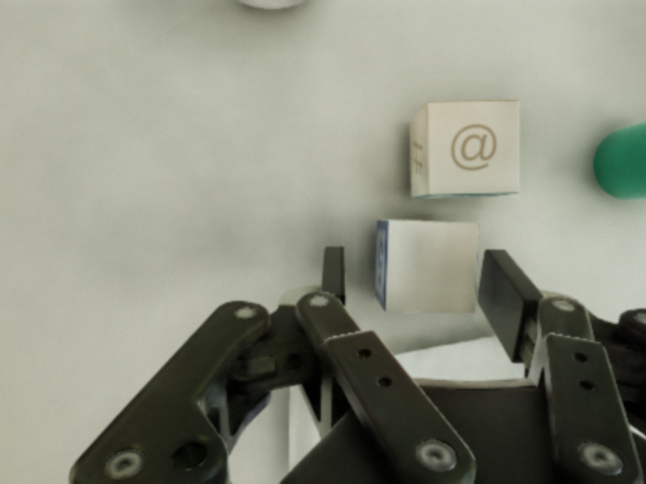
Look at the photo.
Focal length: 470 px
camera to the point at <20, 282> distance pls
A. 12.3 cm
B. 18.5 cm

B. 18.5 cm

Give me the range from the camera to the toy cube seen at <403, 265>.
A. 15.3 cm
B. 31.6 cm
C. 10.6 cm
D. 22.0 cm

A. 15.3 cm

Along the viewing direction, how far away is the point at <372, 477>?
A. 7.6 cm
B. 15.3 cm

A. 7.6 cm

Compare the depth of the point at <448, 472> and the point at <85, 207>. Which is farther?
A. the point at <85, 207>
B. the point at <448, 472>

A. the point at <85, 207>

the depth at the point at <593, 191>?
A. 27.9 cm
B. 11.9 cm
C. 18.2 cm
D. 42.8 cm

C. 18.2 cm

